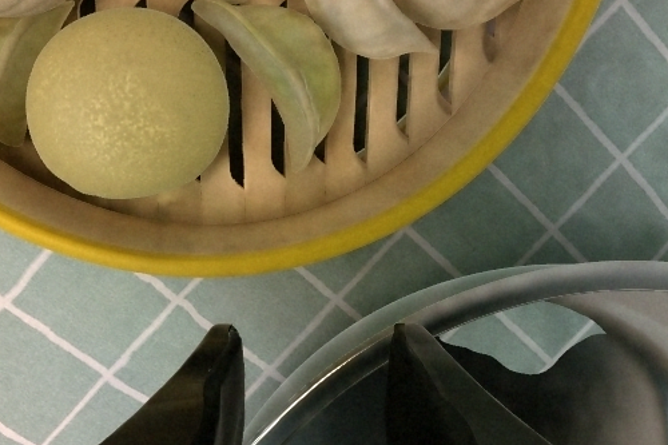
(1) How wide is the yellow bun at (119, 112), for grasping purposes in m?
Solution: 0.051 m
(2) How far does the yellow bun at (119, 112) lie from the point of view of this shot in m?
Solution: 0.158 m
(3) how far between the yellow bun at (119, 112) and the green dumpling at (278, 31)
Give it in m.
Solution: 0.050 m
